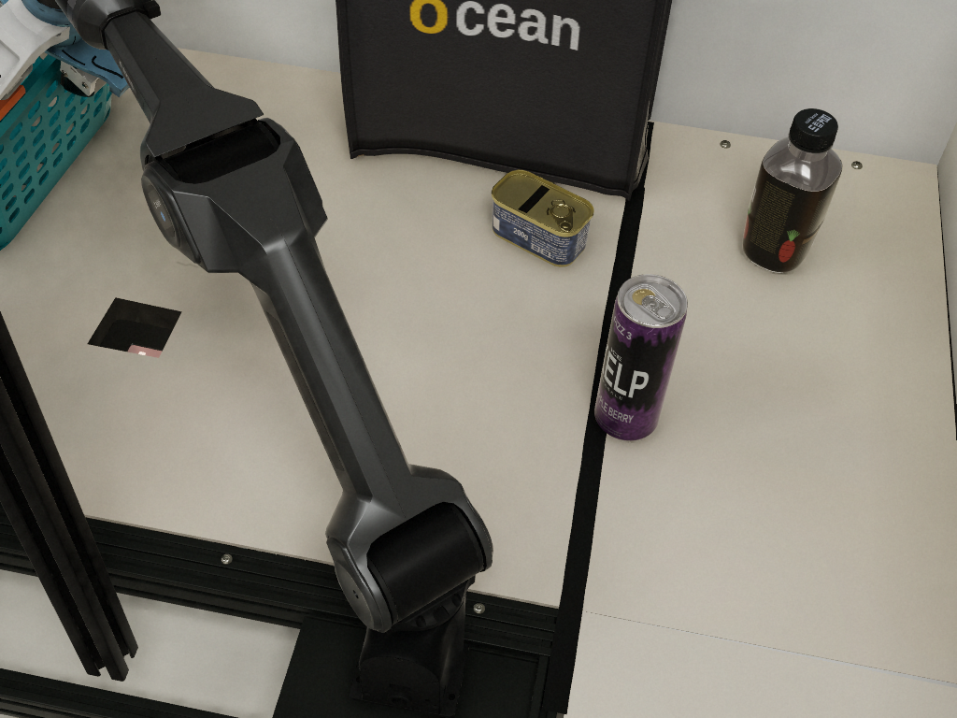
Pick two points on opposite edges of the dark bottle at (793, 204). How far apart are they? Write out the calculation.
Real size ≈ 7.2 cm
Edge pixels: (753, 191), (826, 215)
Size in pixels = sqrt((826 - 753)^2 + (215 - 191)^2) = 77 px
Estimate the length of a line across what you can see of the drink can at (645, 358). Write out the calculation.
Real size ≈ 5.6 cm
Edge pixels: (605, 348), (673, 365)
Size in pixels = sqrt((673 - 605)^2 + (365 - 348)^2) = 70 px
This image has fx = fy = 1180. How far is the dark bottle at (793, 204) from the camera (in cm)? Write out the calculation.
Depth = focal length * real size / size in pixels = 1180 * 7.2 / 77 = 110.3 cm
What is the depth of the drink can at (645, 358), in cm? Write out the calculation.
Depth = focal length * real size / size in pixels = 1180 * 5.6 / 70 = 94.4 cm
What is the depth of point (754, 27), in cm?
118.3
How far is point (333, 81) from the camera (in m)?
1.316
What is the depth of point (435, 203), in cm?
119.8
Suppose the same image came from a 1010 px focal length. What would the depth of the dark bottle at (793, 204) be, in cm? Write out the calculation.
Depth = focal length * real size / size in pixels = 1010 * 7.2 / 77 = 94.4 cm
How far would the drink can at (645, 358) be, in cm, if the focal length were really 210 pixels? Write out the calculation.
Depth = focal length * real size / size in pixels = 210 * 5.6 / 70 = 16.8 cm
